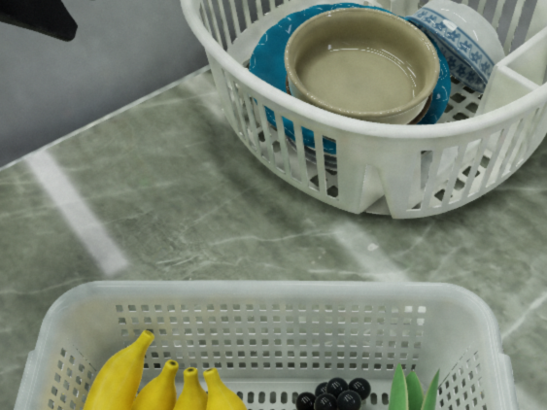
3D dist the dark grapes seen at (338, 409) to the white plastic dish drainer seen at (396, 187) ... 21.9cm
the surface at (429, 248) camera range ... 73.4cm
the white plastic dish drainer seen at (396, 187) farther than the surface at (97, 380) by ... 10.2cm
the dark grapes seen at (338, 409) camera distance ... 57.3cm
